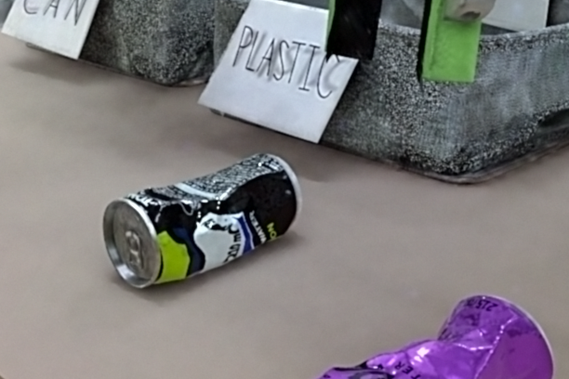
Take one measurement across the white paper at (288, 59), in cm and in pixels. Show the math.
True span ≈ 9.5 cm
Edge pixels: (257, 123), (314, 9)
Span in the image = √((314 - 257)² + (123 - 9)²) = 127 px
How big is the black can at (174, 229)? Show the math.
True span ≈ 11.9 cm
Edge pixels: (106, 251), (301, 191)
Span in the image = √((301 - 106)² + (251 - 191)²) = 204 px
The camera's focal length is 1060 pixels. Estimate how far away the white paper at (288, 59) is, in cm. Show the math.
Distance = focal length × true span / span in the image = 1060 × 9.5 / 127 = 79.3 cm
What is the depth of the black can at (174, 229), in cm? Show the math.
Distance = focal length × true span / span in the image = 1060 × 11.9 / 204 = 61.8 cm
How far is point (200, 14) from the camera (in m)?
0.956
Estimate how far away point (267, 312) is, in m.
0.562
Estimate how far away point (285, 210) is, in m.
0.632
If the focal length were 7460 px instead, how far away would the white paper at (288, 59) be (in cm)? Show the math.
Distance = focal length × true span / span in the image = 7460 × 9.5 / 127 = 558.0 cm
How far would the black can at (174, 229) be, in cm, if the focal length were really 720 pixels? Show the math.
Distance = focal length × true span / span in the image = 720 × 11.9 / 204 = 42.0 cm
